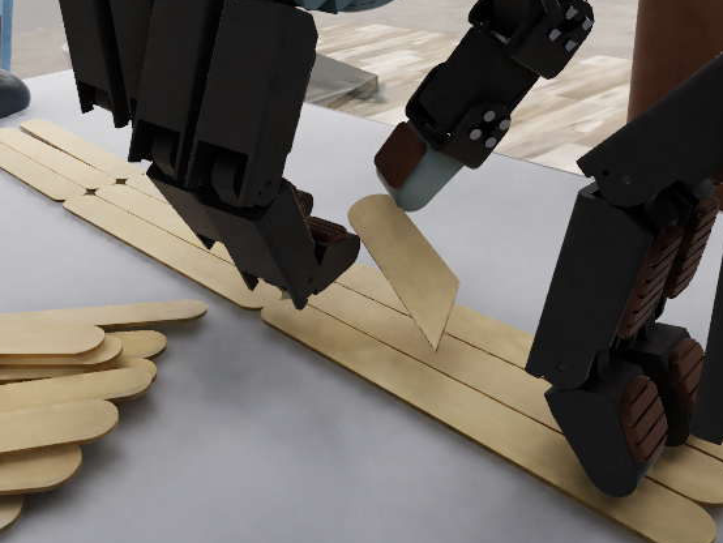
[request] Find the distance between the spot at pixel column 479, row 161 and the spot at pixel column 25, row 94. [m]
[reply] 0.390
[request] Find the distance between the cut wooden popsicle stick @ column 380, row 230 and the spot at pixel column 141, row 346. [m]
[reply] 0.087
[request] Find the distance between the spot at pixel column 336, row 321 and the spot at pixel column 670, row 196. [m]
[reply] 0.119
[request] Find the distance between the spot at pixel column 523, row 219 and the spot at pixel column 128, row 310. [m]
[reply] 0.170
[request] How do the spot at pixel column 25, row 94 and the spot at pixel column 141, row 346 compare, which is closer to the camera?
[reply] spot at pixel column 141, row 346
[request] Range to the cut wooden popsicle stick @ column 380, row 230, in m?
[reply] 0.271
